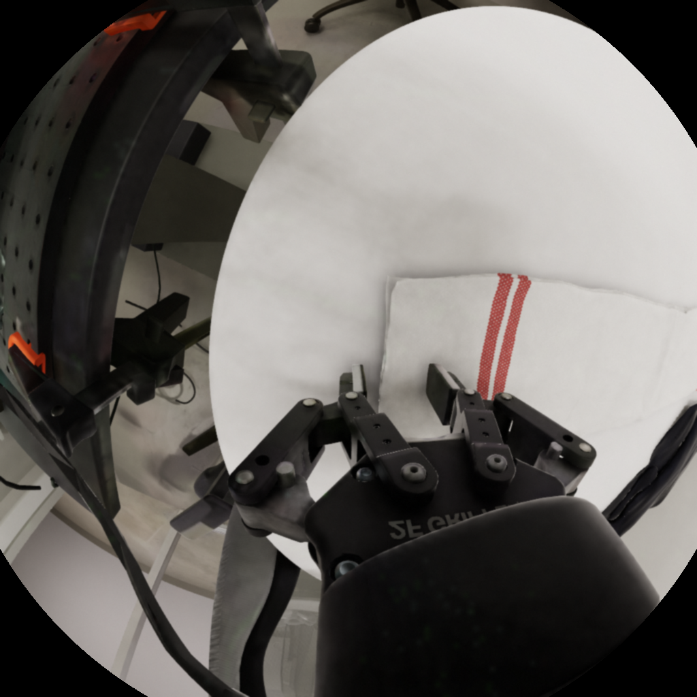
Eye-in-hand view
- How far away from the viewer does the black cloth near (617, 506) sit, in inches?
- 10in
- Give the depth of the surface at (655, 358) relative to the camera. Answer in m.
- 0.17m
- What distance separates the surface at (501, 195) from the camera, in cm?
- 13cm
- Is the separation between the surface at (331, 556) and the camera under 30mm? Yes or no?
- no
